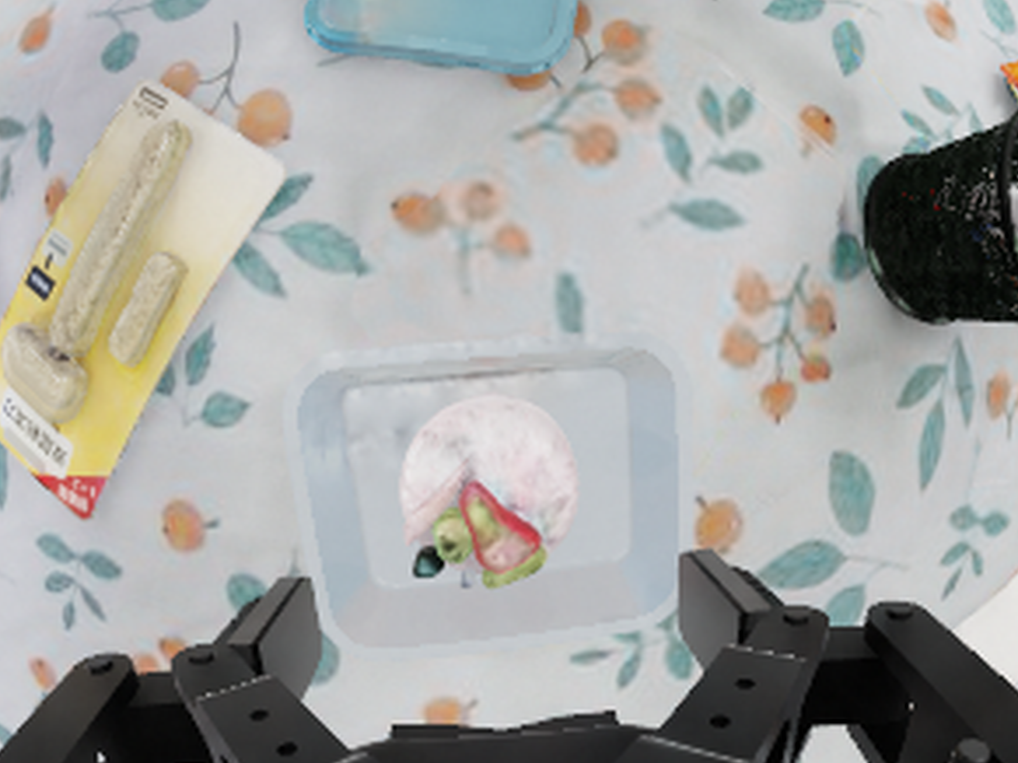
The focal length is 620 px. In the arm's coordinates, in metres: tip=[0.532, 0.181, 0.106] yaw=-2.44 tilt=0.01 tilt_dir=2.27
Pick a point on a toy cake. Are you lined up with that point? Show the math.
Toy cake: at (463, 502)
Where the gripper would land: (492, 512)
Gap right in the picture ≈ -0.009 m
Gap up in the picture ≈ 0.003 m
Picture right, in the arm's axes = (cos(yaw), sin(yaw)) = (cos(-2.44), sin(-2.44)) = (-0.764, -0.645)
Picture up, in the arm's axes = (-sin(yaw), cos(yaw)) = (0.645, -0.764)
Move = gap right × picture right + gap up × picture up = -0.009 × (-0.764, -0.645) + 0.003 × (0.645, -0.764) = (0.009, 0.004) m
Goal = tip + move = (0.532, 0.181) + (0.009, 0.004) = (0.541, 0.185) m
Distance to move = √(0.009² + 0.004²) = 0.010 m
Lined up (within 0.02 m)? 0.010 < 0.02, so yes
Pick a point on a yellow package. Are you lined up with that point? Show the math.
Yellow package: at (78, 386)
Where the gripper would land: (492, 512)
Gap right in the picture ≈ -0.185 m
Gap up in the picture ≈ 0.054 m
Picture right, in the arm's axes = (cos(yaw), sin(yaw)) = (cos(-2.44), sin(-2.44)) = (-0.764, -0.645)
Picture up, in the arm's axes = (-sin(yaw), cos(yaw)) = (0.645, -0.764)
Move = gap right × picture right + gap up × picture up = -0.185 × (-0.764, -0.645) + 0.054 × (0.645, -0.764) = (0.176, 0.078) m
Goal = tip + move = (0.532, 0.181) + (0.176, 0.078) = (0.708, 0.259) m
Distance to move = √(0.176² + 0.078²) = 0.193 m
Lined up (within 0.02 m)? 0.193 ≥ 0.02, so no
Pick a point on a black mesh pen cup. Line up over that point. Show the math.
Black mesh pen cup: at (953, 288)
Where the gripper would land: (492, 512)
Gap right in the picture ≈ 0.192 m
Gap up in the picture ≈ 0.072 m
Picture right, in the arm's axes = (cos(yaw), sin(yaw)) = (cos(-2.44), sin(-2.44)) = (-0.764, -0.645)
Picture up, in the arm's axes = (-sin(yaw), cos(yaw)) = (0.645, -0.764)
Move = gap right × picture right + gap up × picture up = 0.192 × (-0.764, -0.645) + 0.072 × (0.645, -0.764) = (-0.100, -0.179) m
Goal = tip + move = (0.532, 0.181) + (-0.100, -0.179) = (0.432, 0.002) m
Distance to move = √((-0.100)² + (-0.179)²) = 0.205 m
Lined up before moving (within 0.02 m)? 0.205 ≥ 0.02, so no
